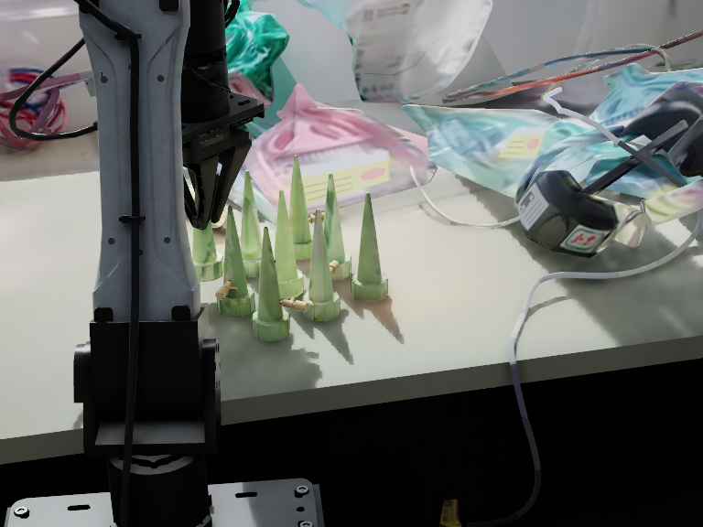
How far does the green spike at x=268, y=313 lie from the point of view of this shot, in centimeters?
About 120 centimetres
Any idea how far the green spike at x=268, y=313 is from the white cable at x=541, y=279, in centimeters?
About 24 centimetres
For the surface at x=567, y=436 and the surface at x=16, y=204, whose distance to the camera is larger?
The surface at x=567, y=436
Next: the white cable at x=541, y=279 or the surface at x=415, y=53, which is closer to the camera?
The white cable at x=541, y=279
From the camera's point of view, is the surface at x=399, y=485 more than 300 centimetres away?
No
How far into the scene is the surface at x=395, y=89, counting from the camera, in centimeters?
About 157 centimetres
